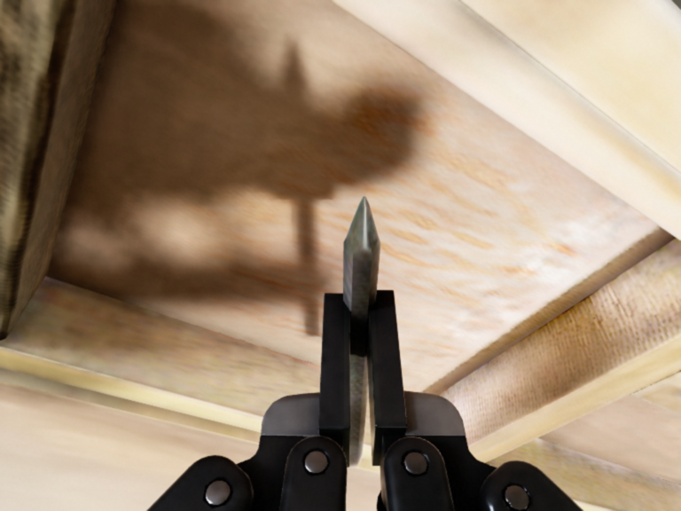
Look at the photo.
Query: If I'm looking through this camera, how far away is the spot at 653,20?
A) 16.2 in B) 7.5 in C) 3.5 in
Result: C
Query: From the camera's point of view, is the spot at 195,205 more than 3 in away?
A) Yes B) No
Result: A
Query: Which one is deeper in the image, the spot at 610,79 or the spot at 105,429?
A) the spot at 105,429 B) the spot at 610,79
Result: A
